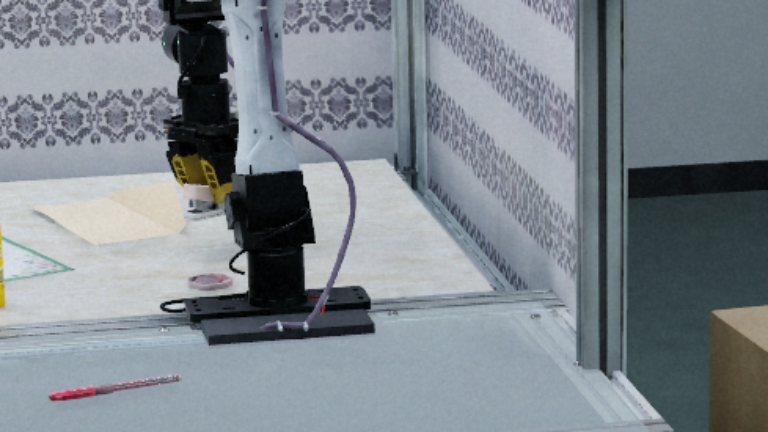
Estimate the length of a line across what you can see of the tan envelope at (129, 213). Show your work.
Actual span ≈ 15.0 cm
Opposite edges: (59, 224), (180, 206)
Apparent span = √((180 - 59)² + (224 - 206)²) = 122 px
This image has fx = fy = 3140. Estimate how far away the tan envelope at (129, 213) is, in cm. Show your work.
Distance from the camera = focal length × actual span / apparent span = 3140 × 15.0 / 122 = 386.1 cm
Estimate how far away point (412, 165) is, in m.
4.235
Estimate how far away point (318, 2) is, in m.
4.184
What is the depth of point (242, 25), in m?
3.393
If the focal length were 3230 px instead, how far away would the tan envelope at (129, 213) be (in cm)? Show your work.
Distance from the camera = focal length × actual span / apparent span = 3230 × 15.0 / 122 = 397.1 cm
